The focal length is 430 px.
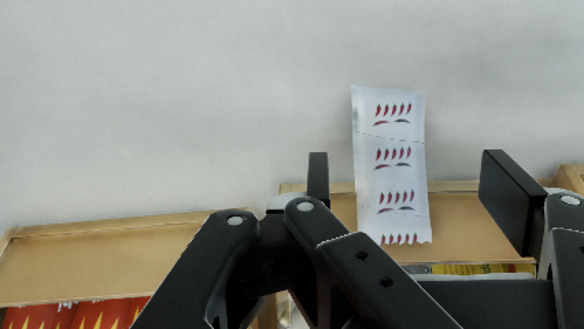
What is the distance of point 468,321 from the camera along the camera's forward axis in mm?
86

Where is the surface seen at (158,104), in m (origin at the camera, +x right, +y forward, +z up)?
(-0.065, 0.218, 0.033)

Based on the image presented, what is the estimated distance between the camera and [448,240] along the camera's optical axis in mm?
234

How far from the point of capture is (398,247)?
234mm

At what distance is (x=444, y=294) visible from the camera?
3.64 inches

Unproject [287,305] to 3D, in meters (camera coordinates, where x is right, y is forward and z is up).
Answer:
(0.000, 0.240, -0.069)

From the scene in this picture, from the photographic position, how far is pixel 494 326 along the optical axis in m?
0.08

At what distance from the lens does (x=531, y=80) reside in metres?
0.20

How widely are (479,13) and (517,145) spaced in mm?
95

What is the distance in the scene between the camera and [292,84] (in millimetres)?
204

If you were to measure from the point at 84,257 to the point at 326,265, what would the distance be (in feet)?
0.75

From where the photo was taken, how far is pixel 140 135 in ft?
0.77

